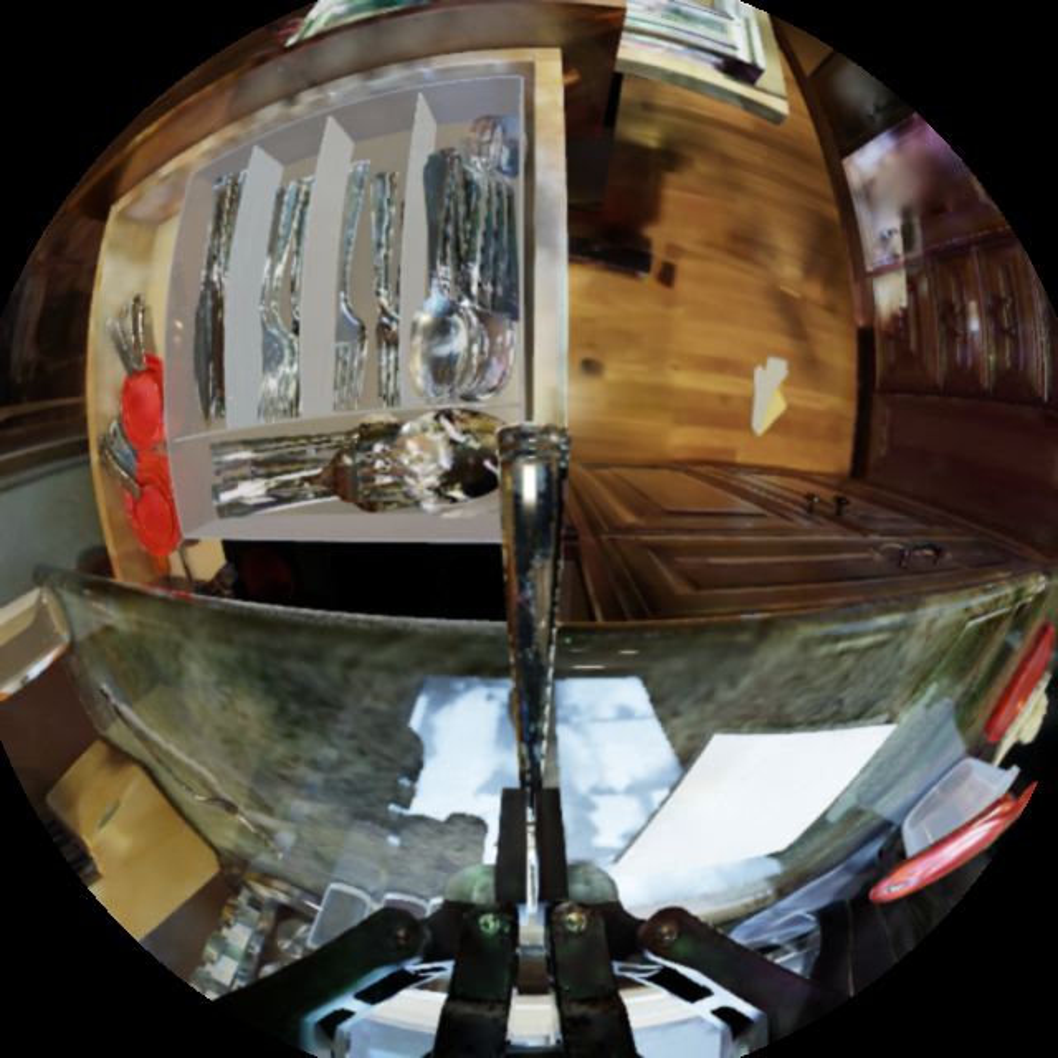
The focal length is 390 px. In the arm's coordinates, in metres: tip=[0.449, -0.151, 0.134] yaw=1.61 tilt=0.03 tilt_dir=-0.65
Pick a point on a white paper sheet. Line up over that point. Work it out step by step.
White paper sheet: at (781, 772)
Where the gripper would land: (533, 702)
Error right in the picture ≈ 0.141 m
Error up in the picture ≈ -0.071 m
Picture right, in the arm's axes = (cos(yaw), sin(yaw)) = (cos(1.61), sin(1.61)) = (-0.039, 0.999)
Picture up, in the arm's axes = (-sin(yaw), cos(yaw)) = (-0.999, -0.039)
Move = error right * picture right + error up * picture up = 0.141 * (-0.039, 0.999) + (-0.071) * (-0.999, -0.039) = (0.065, 0.144) m
New position = tip + move = (0.449, -0.151) + (0.065, 0.144) = (0.514, -0.007) m
Length of the move = sqrt(0.065^2 + 0.144^2) = 0.158 m
Already lined up (within 0.02 m)? 0.158 >= 0.02, so no
